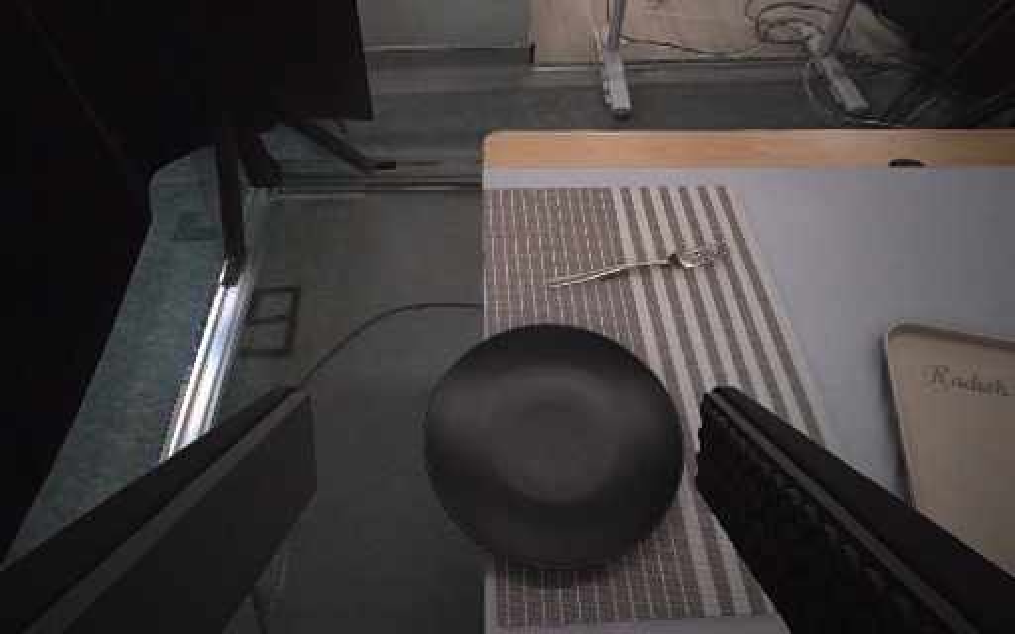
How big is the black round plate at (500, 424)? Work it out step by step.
Physical size: about 20.6 cm
Edges: (424, 446), (683, 446)
Apparent size = 683 - 424 = 259 px
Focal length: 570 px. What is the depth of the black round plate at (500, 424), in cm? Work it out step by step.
Depth = focal length * physical size / apparent size = 570 * 20.6 / 259 = 45.3 cm
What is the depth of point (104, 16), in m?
1.11
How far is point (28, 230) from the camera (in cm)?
92.2
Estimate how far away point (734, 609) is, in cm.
40.4
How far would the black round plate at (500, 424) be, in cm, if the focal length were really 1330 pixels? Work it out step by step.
Depth = focal length * physical size / apparent size = 1330 * 20.6 / 259 = 105.8 cm
